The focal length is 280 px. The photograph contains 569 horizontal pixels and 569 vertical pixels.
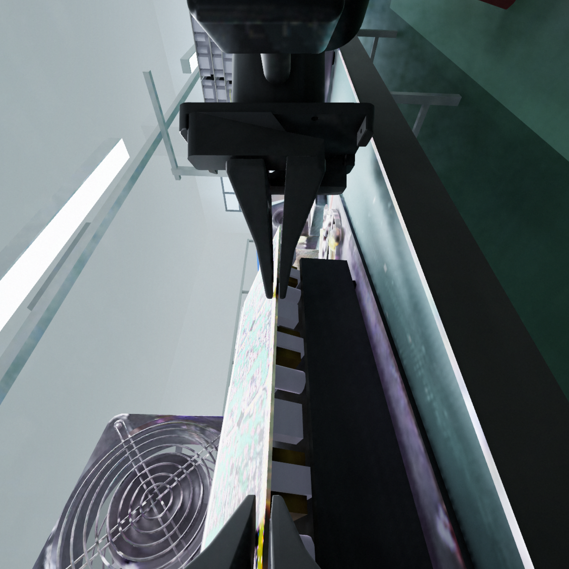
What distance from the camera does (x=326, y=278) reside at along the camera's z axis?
0.681 ft

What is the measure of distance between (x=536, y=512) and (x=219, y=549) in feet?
0.266

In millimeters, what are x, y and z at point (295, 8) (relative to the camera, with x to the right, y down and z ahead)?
(3, -71, 71)

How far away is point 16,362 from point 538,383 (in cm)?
102.7

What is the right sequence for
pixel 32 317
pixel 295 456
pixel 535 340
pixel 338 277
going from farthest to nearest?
pixel 535 340 → pixel 32 317 → pixel 338 277 → pixel 295 456

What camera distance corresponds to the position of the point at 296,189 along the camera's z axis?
5.62 inches

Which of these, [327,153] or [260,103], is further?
[327,153]

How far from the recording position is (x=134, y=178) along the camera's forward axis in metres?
1.262

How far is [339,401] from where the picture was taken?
136 millimetres

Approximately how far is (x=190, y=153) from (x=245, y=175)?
1.17 inches

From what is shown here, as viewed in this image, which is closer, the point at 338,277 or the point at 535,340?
the point at 338,277

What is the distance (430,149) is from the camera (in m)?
1.628

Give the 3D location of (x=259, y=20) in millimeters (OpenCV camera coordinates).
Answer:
(-7, -71, 74)

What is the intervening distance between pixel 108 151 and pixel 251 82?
1023mm

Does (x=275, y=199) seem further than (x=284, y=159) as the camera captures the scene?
Yes

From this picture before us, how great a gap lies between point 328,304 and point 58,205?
87.1 centimetres

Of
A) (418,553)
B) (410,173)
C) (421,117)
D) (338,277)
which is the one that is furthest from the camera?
(421,117)

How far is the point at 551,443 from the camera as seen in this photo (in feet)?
0.275

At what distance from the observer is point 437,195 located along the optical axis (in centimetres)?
15.8

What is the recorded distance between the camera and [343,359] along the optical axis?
0.155 meters

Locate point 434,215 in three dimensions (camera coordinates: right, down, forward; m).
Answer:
(0.079, -0.036, 0.147)

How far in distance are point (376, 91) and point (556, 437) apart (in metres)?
0.281

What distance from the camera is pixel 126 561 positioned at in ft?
0.814
